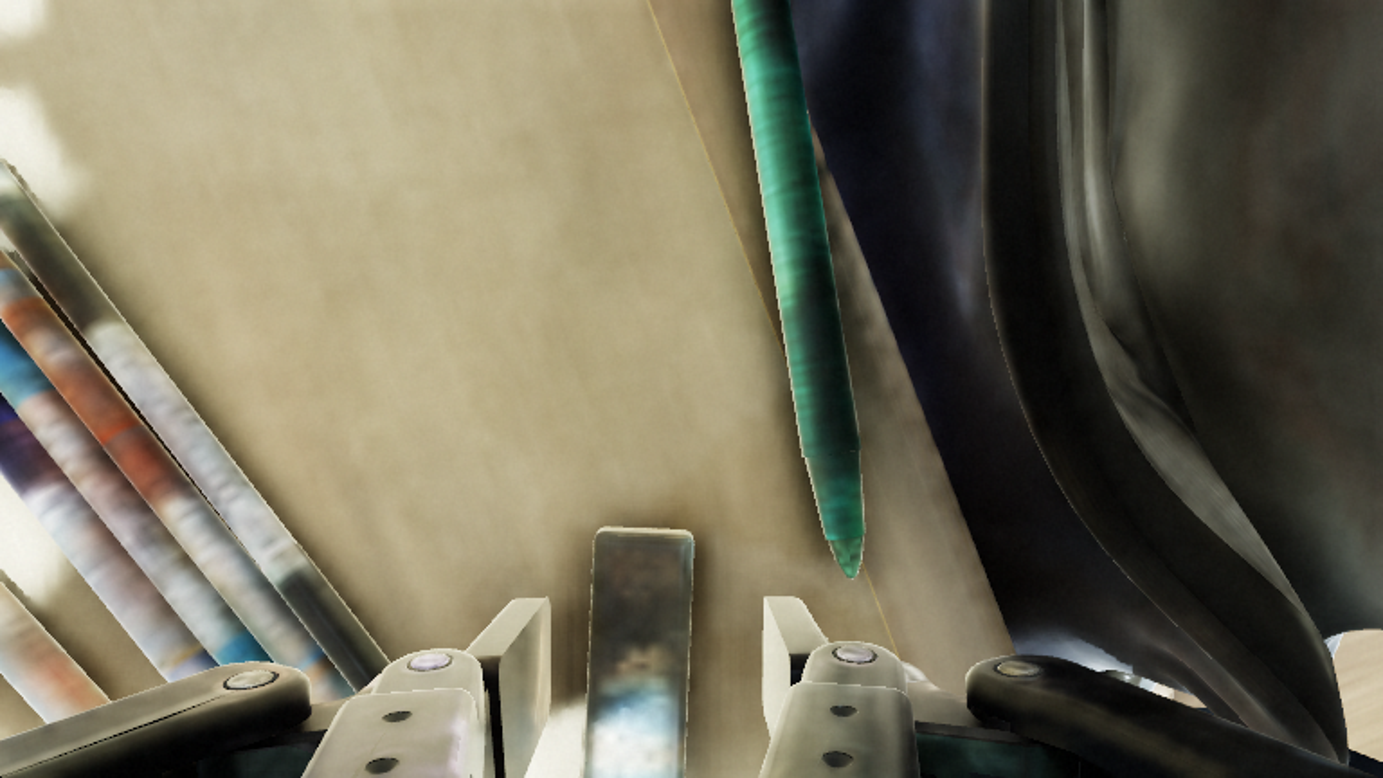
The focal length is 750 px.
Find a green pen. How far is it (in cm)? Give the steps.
Location: (814, 314)
Edges: (776, 291), (835, 282)
Size in the image = √((835 - 776)² + (291 - 282)²) = 60 px
Actual size ≈ 1.1 cm
Depth = focal length · actual size / size in the image = 750 · 1.1 / 60 = 13.8 cm
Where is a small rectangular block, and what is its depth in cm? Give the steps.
Location: (652, 712)
Edges: (588, 651), (689, 655)
Size in the image = √((689 - 588)² + (655 - 651)²) = 101 px
Actual size ≈ 1.9 cm
Depth = focal length · actual size / size in the image = 750 · 1.9 / 101 = 14.1 cm
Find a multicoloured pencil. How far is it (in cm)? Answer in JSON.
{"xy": [116, 427], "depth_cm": 14.4}
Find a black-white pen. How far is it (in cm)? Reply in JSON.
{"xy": [240, 519], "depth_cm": 14.4}
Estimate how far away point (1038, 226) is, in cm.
10.7
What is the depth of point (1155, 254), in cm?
18.9
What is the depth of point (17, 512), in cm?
15.1
